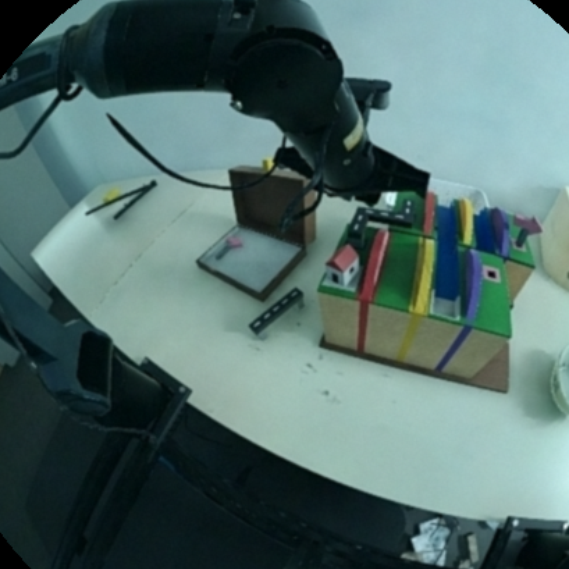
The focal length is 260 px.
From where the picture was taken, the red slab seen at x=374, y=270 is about 0.262 metres away.
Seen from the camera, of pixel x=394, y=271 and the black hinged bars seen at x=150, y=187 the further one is the black hinged bars seen at x=150, y=187.
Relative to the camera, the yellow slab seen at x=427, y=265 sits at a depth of 0.244 metres.
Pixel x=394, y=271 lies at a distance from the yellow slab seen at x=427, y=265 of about 0.044 metres.
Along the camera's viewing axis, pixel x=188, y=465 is 0.311 metres out.
